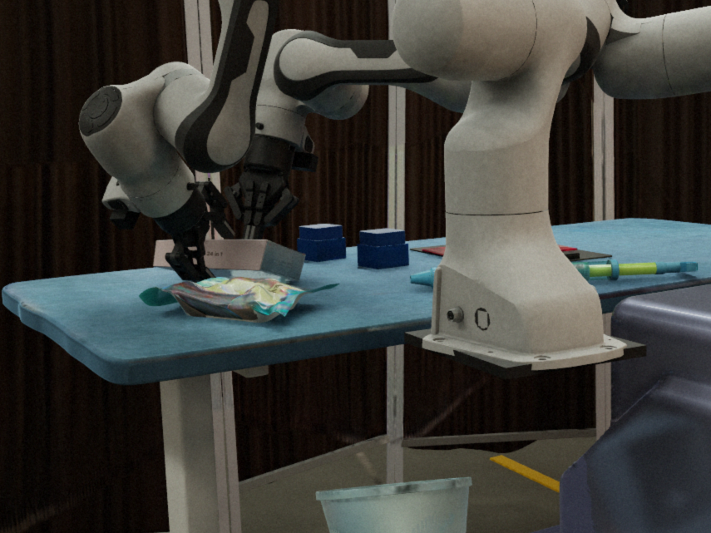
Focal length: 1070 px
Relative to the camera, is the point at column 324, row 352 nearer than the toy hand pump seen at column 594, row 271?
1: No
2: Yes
2
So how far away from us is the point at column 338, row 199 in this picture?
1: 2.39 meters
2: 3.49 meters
1
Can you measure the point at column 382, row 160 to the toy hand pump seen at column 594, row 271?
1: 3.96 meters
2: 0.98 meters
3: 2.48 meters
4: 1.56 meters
2
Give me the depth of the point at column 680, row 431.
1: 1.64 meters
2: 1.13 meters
2
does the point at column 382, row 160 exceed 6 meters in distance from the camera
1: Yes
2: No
2
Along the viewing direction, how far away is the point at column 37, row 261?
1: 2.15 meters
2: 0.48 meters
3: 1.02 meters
1
